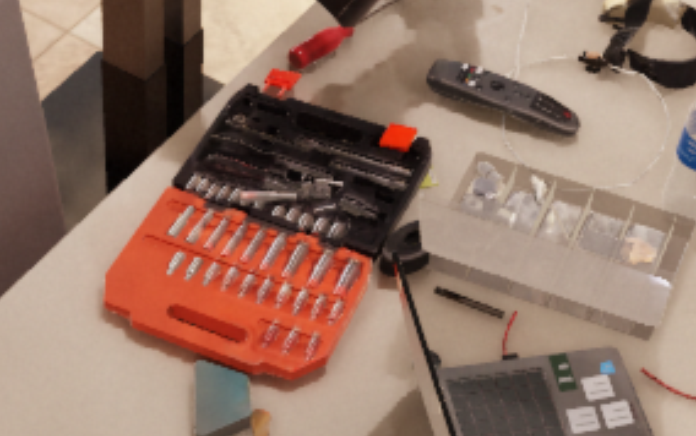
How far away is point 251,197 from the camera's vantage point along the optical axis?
2142 mm

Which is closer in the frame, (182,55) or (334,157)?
(334,157)

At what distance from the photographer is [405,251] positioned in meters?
2.093

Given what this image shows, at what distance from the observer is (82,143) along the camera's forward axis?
305.0cm

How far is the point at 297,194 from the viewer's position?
7.091 ft

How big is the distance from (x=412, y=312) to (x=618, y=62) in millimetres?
688

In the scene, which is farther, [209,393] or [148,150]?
[148,150]

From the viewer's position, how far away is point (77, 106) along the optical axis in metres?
3.108

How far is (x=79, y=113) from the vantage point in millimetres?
3096

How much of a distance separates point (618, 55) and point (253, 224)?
544 millimetres

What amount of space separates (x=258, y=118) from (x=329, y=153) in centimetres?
10.1

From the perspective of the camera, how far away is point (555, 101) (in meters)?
2.297

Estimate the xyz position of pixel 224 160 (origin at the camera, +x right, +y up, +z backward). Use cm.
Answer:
(-14.6, 6.8, -218.3)

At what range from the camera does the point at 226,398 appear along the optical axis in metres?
1.960

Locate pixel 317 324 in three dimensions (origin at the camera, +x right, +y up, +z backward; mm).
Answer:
(-34, -116, -2032)

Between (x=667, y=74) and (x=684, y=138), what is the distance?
24.6 cm
